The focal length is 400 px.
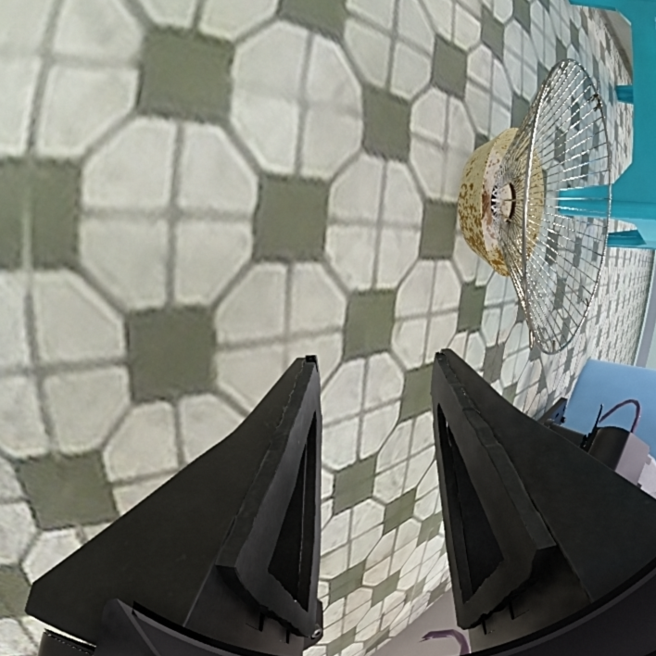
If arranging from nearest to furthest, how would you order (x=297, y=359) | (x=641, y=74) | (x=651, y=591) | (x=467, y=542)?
1. (x=651, y=591)
2. (x=467, y=542)
3. (x=297, y=359)
4. (x=641, y=74)

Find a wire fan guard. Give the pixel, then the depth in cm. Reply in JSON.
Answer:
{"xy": [508, 177], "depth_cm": 26.2}

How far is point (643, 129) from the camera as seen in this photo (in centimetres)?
31.8

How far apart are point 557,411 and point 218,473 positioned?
576mm

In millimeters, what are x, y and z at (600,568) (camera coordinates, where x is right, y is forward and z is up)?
(27, 30, -27)

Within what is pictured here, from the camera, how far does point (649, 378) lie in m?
0.58

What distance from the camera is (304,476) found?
0.291ft

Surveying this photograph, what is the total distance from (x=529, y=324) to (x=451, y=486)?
5.88 inches

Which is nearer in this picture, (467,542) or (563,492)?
(563,492)

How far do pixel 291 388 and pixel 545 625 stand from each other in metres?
0.06

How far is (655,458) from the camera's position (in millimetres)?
517

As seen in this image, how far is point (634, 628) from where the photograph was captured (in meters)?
0.01

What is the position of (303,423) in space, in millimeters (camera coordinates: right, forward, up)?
(-5, 77, -19)

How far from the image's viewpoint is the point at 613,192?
359mm

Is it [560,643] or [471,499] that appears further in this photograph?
[471,499]

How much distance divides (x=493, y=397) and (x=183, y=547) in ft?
0.18

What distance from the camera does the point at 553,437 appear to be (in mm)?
53

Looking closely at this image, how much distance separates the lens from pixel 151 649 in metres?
0.01
